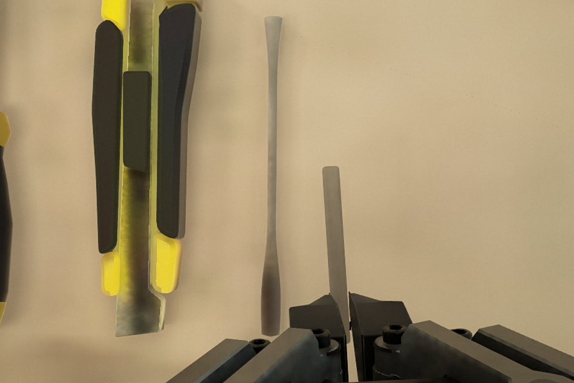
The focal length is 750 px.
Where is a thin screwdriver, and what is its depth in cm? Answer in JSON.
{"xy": [267, 313], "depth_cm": 28.2}
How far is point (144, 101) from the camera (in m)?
0.284
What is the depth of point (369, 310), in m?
0.188
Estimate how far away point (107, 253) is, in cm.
28.4
